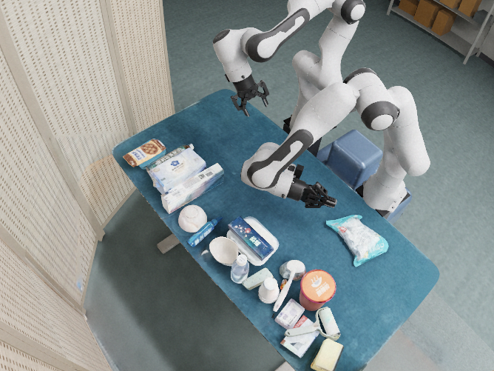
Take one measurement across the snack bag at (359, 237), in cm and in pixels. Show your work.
Physical size ≈ 20.1 cm
Endpoints: (345, 217), (373, 257)
Size in pixels = √((373 - 345)² + (257 - 217)²) = 49 px
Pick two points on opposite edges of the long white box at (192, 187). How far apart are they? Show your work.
Physical size ≈ 28.0 cm
Endpoints: (162, 205), (223, 170)
Size in pixels = √((223 - 162)² + (205 - 170)²) = 70 px
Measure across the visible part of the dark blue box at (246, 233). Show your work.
Physical size ≈ 17.9 cm
Endpoints: (233, 220), (268, 255)
Size in pixels = √((268 - 233)² + (255 - 220)²) = 49 px
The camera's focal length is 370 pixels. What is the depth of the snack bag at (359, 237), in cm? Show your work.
Depth = focal length · physical size / size in pixels = 370 · 20.1 / 49 = 151.8 cm
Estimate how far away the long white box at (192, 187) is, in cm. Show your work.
Depth = focal length · physical size / size in pixels = 370 · 28.0 / 70 = 148.0 cm
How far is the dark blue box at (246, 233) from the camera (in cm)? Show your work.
Depth = focal length · physical size / size in pixels = 370 · 17.9 / 49 = 135.2 cm
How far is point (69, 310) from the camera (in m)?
1.589
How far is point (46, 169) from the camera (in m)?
1.395
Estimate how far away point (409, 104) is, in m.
1.045
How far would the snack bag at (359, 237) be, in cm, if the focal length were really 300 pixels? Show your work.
Depth = focal length · physical size / size in pixels = 300 · 20.1 / 49 = 123.1 cm
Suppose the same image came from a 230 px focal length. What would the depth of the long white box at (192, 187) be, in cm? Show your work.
Depth = focal length · physical size / size in pixels = 230 · 28.0 / 70 = 92.0 cm
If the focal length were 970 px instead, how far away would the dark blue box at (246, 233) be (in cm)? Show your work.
Depth = focal length · physical size / size in pixels = 970 · 17.9 / 49 = 354.3 cm
